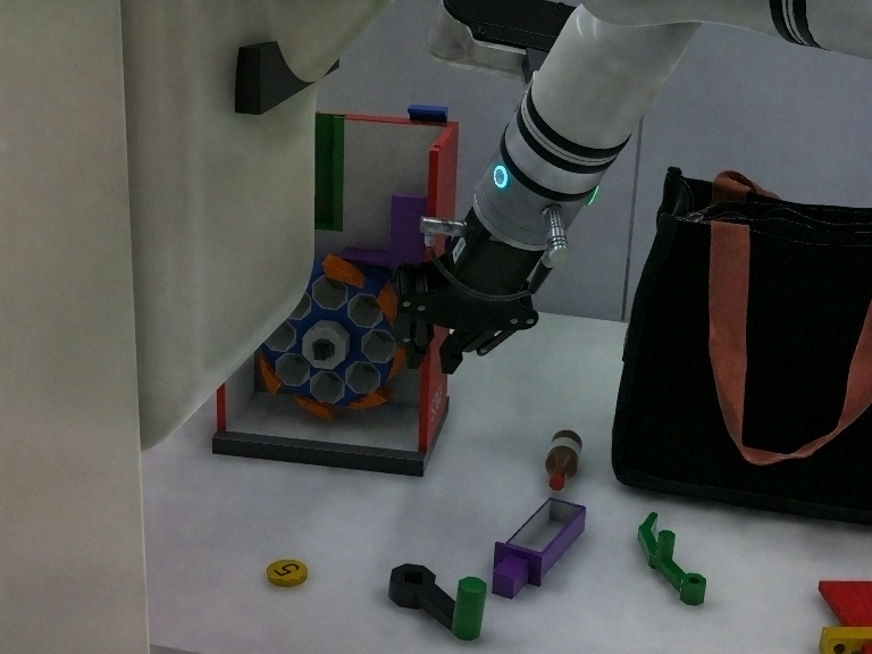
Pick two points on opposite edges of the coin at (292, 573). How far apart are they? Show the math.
Real size ≈ 2.4 cm
Endpoints: (267, 573), (307, 573)
Apparent size = 307 - 267 = 40 px
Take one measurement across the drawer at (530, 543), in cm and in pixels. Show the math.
Real size ≈ 3.1 cm
Endpoints: (515, 532), (555, 563)
Apparent size = √((555 - 515)² + (563 - 532)²) = 51 px
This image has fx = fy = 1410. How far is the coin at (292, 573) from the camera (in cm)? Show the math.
Depth = focal length · real size / apparent size = 1410 · 2.4 / 40 = 84.6 cm
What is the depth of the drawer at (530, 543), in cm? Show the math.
Depth = focal length · real size / apparent size = 1410 · 3.1 / 51 = 85.7 cm
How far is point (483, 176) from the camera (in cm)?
76.8
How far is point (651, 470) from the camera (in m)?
0.944
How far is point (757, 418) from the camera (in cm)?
92.6
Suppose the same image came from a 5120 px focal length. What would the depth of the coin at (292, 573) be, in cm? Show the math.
Depth = focal length · real size / apparent size = 5120 · 2.4 / 40 = 307.2 cm
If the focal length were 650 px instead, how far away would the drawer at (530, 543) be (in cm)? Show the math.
Depth = focal length · real size / apparent size = 650 · 3.1 / 51 = 39.5 cm
